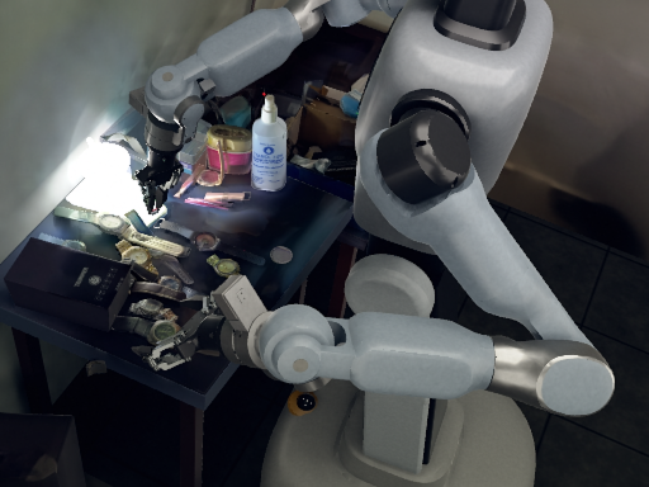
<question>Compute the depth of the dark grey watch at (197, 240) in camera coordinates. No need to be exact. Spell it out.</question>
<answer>One hundred eighty-four centimetres</answer>
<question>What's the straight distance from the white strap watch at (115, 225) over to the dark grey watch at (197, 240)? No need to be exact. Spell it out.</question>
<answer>Sixteen centimetres</answer>
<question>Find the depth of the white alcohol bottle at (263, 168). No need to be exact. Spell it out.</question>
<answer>One hundred ninety-one centimetres</answer>
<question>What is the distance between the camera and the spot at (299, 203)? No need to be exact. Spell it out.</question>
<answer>One hundred ninety-four centimetres</answer>
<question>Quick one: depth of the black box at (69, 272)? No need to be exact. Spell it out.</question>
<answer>One hundred sixty-five centimetres</answer>
